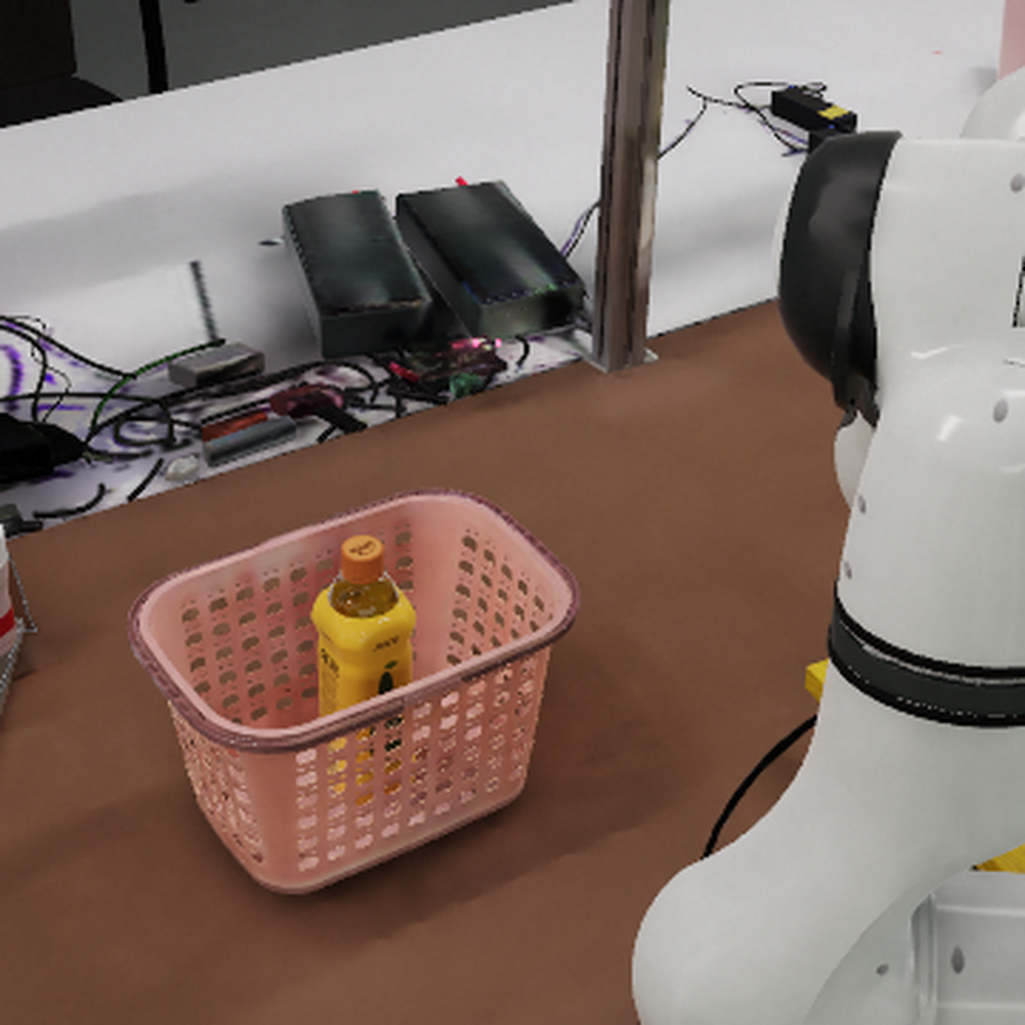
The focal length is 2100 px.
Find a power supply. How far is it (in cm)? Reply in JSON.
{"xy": [345, 291], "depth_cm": 203.8}
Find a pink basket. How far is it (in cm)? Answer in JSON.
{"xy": [283, 810], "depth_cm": 140.1}
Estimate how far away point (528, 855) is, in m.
1.510
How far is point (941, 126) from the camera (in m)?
2.528
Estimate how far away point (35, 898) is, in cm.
145.6
